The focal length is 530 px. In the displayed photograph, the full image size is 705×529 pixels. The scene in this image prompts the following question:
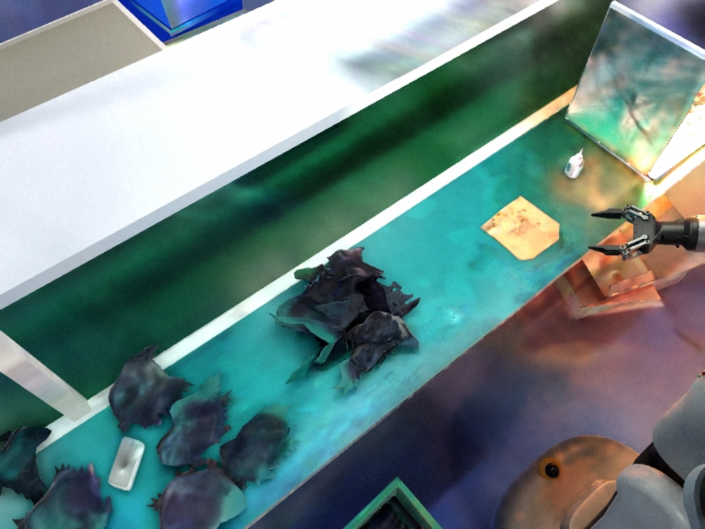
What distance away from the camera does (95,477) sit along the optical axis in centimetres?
110.7

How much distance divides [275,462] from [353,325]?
34.6cm

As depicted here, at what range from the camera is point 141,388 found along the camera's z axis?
117.7 cm

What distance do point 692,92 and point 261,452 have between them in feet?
4.25

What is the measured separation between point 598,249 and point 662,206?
1.40m

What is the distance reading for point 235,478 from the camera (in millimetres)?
1086

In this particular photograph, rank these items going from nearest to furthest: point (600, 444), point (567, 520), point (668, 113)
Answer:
1. point (668, 113)
2. point (567, 520)
3. point (600, 444)

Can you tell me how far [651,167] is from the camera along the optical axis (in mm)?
1485

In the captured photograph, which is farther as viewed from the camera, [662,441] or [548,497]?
[548,497]

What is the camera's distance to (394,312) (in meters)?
1.26

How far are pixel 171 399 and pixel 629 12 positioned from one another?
142.2 cm

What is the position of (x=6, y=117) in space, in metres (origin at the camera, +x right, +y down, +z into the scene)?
(-0.751, -0.320, 1.161)

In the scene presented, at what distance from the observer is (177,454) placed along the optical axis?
110.1 cm

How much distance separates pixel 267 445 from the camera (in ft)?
3.63

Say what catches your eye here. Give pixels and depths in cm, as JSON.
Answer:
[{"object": "green crate", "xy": [421, 516], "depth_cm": 128.4}, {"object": "crumpled sheet", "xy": [314, 324], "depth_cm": 121.3}, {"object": "crumpled dark scrap", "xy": [368, 341], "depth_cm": 121.3}, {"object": "tan card", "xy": [528, 231], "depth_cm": 142.4}]

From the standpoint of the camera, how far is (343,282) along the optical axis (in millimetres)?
1268

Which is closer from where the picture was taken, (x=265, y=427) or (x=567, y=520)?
(x=265, y=427)

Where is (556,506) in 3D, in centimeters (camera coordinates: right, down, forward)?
(58.0, 68.7, 151.7)
